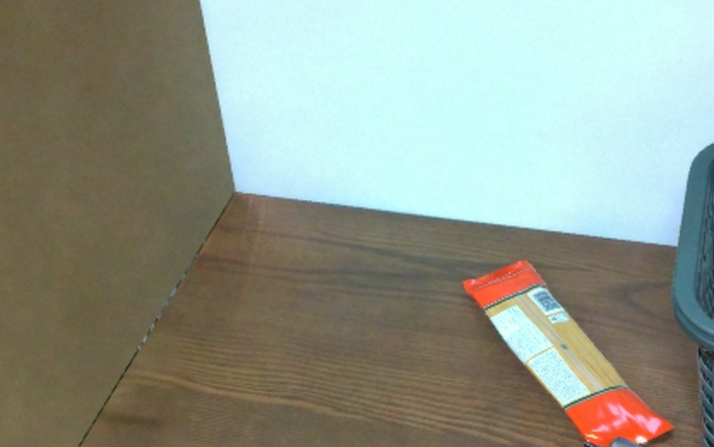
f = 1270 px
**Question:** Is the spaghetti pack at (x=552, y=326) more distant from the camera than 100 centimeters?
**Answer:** Yes

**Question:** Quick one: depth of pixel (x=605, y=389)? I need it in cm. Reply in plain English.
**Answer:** Pixel (x=605, y=389) lies at roughly 131 centimeters from the camera.

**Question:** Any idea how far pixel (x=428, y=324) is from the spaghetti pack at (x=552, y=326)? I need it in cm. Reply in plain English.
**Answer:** The Euclidean distance from pixel (x=428, y=324) to the spaghetti pack at (x=552, y=326) measures 15 centimeters.

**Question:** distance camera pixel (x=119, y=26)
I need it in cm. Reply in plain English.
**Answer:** Pixel (x=119, y=26) is at a depth of 134 centimeters.

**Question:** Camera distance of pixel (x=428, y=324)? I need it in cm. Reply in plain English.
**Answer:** From the viewpoint of this photo, pixel (x=428, y=324) is 146 centimeters away.

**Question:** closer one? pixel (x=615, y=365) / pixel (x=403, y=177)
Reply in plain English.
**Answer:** In this photo, of pixel (x=615, y=365) and pixel (x=403, y=177), the one closer to the camera is pixel (x=615, y=365).

